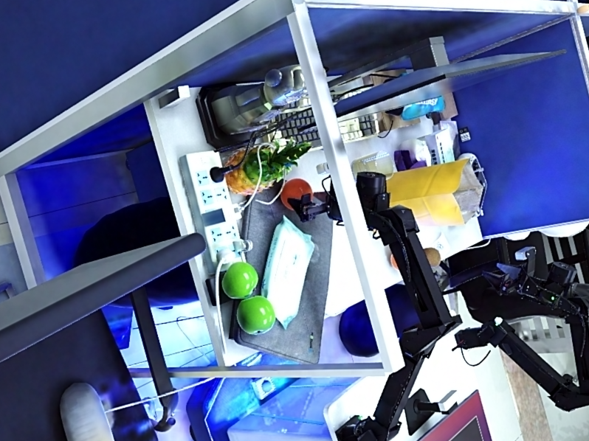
Operator: From the camera, how far is the light blue wipes pack at 293,259 in m? Roughly is fine.
Robot: 1.5
Operator: From the camera, how far is the green apple at 260,316 in m? Roughly is fine.
Robot: 1.3
Operator: From the camera, how far is the black monitor at 440,72 in m? Roughly is fine.
Robot: 1.2
Operator: From the camera, how far is point 580,163 in m? Roughly is fine.
Robot: 2.0
Operator: From the camera, how far is point 66,414 in m? Roughly is fine.
Robot: 1.4
Operator: From the camera, how far is the power strip at 211,195 in m? Roughly is fine.
Robot: 1.4
Operator: distance camera point 150,56
(Unit: m) Roughly is fine.
Robot: 1.3
Operator: Please estimate how far the power strip at 211,195 lies from point 580,163. (Unit: m) Roughly is fine.
Robot: 1.2
